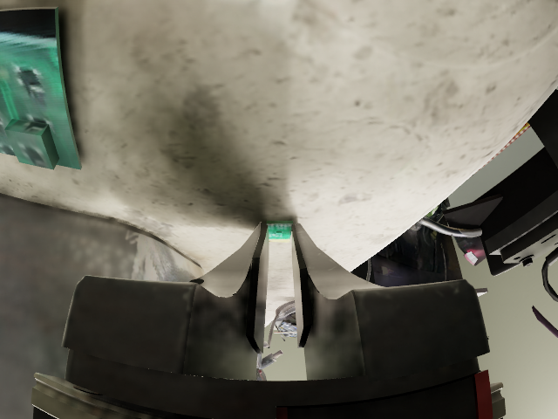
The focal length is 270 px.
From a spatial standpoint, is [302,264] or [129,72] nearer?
[129,72]

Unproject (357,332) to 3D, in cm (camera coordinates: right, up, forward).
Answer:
(1.0, -1.5, 3.0)

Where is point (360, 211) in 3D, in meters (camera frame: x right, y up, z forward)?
(0.043, -0.001, 0.137)

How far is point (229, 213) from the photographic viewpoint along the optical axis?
13.7 centimetres

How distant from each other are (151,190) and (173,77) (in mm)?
64

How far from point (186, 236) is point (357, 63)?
0.448ft

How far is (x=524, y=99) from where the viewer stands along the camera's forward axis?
6.8 cm

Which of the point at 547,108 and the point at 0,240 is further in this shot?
the point at 547,108

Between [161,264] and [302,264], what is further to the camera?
[161,264]

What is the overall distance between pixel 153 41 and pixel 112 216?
115mm

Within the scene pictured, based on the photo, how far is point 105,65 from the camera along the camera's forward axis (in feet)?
0.202

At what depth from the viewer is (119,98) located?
7.3 cm

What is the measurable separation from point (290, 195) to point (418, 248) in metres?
0.952

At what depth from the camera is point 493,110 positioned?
75mm

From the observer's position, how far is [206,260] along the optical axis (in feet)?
0.639

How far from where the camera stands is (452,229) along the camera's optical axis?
2.421 ft

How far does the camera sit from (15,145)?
6.7 centimetres
